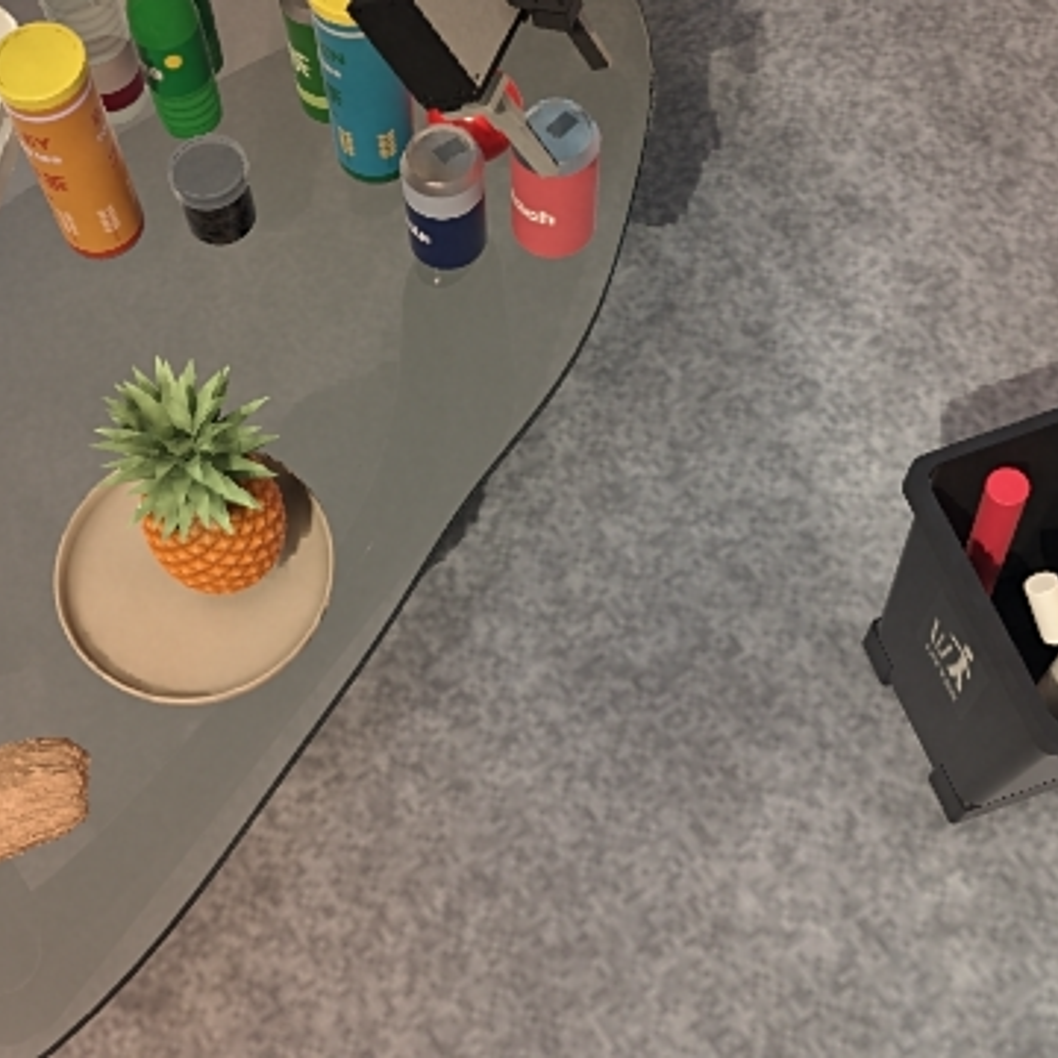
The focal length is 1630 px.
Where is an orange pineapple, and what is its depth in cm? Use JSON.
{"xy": [239, 524], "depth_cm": 106.6}
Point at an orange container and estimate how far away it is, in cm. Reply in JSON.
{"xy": [104, 227], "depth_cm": 125.3}
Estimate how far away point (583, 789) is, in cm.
147.8
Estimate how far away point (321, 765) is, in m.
1.506
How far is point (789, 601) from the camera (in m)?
1.534
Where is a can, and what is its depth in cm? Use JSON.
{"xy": [448, 242], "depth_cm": 121.8}
